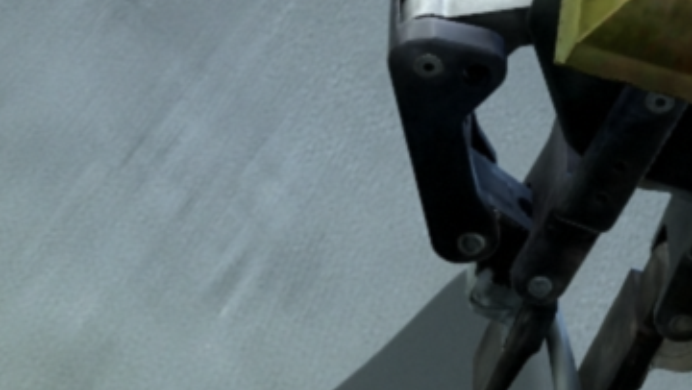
Prompt: camera to the point at x=639, y=0 distance pls
Response: Close to 0.589 meters.

Prompt: camera to the point at x=550, y=81 distance pls
Response: Close to 0.713 meters.

Prompt: camera to the point at x=418, y=77 distance pls
Response: Close to 0.707 meters.

Prompt: camera to the point at x=458, y=187 distance pls
Response: Close to 0.725 meters.

